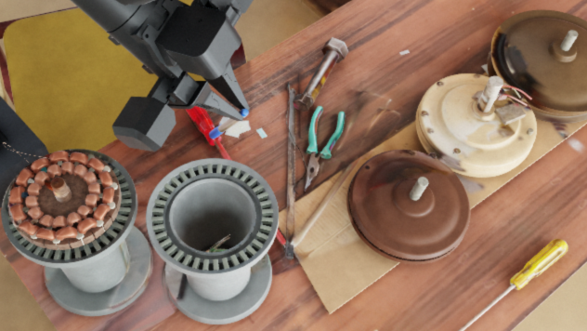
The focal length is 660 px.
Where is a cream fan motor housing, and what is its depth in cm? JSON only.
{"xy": [475, 131], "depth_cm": 99.1}
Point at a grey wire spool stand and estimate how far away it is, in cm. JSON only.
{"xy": [196, 205], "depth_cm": 83.4}
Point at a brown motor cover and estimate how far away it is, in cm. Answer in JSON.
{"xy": [426, 209], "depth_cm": 93.3}
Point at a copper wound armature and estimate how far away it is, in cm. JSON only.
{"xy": [78, 192], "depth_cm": 76.1}
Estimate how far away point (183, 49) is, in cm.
53.9
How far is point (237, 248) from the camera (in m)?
0.77
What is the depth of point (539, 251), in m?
0.97
